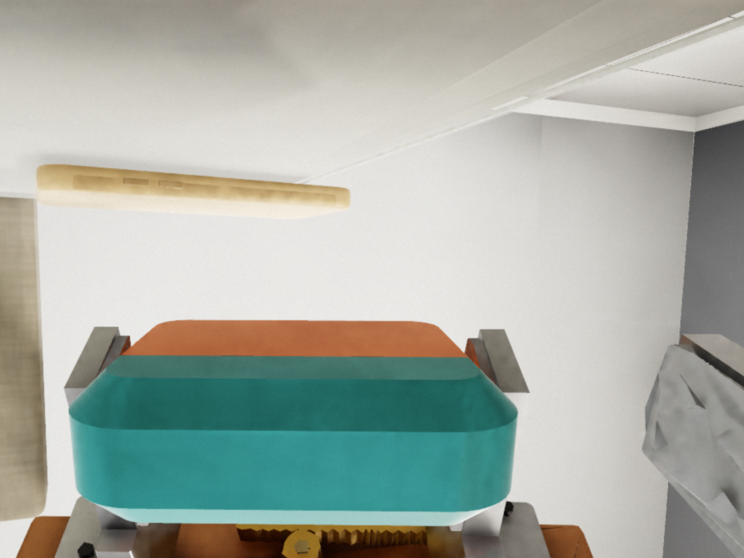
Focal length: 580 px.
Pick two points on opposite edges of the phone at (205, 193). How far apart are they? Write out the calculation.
Real span ≈ 14.7 cm
Edges: (35, 184), (351, 201)
Span in the image = sqrt((351 - 35)^2 + (201 - 184)^2) = 316 px
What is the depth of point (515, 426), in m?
0.07
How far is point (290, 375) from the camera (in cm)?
7.5
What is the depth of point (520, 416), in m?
0.09
